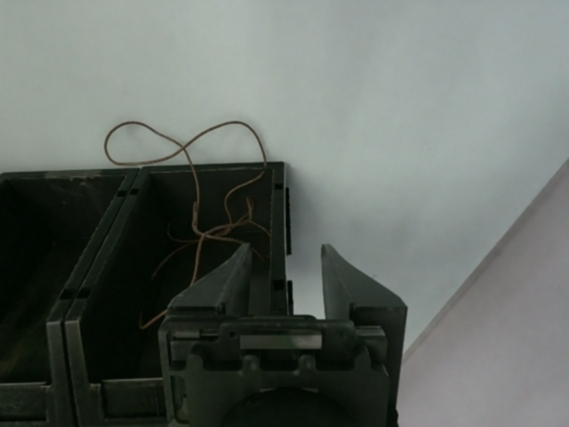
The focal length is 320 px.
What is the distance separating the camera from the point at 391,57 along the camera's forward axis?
0.227 metres

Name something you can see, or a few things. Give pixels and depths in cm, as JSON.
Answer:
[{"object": "thin brown cables", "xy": [202, 238], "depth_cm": 20.3}]

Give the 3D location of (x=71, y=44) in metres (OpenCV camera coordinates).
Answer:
(-0.145, -0.115, 0.220)

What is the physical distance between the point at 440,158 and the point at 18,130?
347 mm

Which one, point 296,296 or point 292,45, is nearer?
point 292,45

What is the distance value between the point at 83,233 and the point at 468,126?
36.2 cm

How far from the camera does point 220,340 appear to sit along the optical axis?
119mm

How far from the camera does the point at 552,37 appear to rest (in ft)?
0.725

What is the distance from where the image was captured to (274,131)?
0.260 metres

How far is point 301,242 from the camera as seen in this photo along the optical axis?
335 mm

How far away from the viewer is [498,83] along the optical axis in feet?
0.784

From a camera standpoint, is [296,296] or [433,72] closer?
[433,72]

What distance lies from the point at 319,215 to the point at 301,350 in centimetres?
20.4

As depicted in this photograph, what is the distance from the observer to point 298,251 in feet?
1.124

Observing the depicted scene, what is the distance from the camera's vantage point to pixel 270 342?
0.377 feet

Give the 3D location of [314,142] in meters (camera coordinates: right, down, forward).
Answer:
(0.025, -0.058, 0.267)

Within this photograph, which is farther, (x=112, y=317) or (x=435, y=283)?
(x=435, y=283)

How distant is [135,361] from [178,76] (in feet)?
0.675
